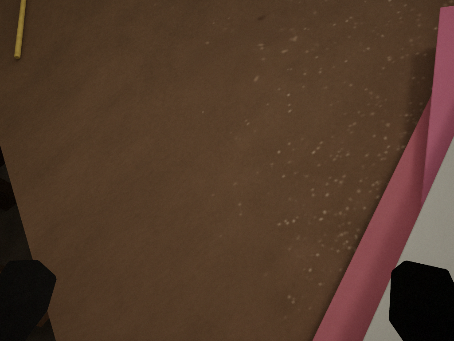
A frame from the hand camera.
Query: Before grasping, in my camera's picture, do I need to go up or down to point straight at point (389, 326)?
Result: Down.
Query: What is the remaining forward travel for the fingers to reach point (414, 180) in cm?
Result: Approximately 16.7 centimetres.
Query: relative position of point (370, 298) wrt fingertips in gripper coords
Give it in cm.
Result: 7.9 centimetres to the right, 7.5 centimetres down, 13.8 centimetres forward.
Query: What is the projected distance from the fingertips to point (389, 326) along the approach direction in cm?
Result: Approximately 8.4 centimetres.
Query: Which way is point (389, 326), left or right of the gripper jaws?
Result: Right.
Query: Relative to my fingertips, how far to the side is point (414, 180) in cm?
Result: 10.8 centimetres to the right.
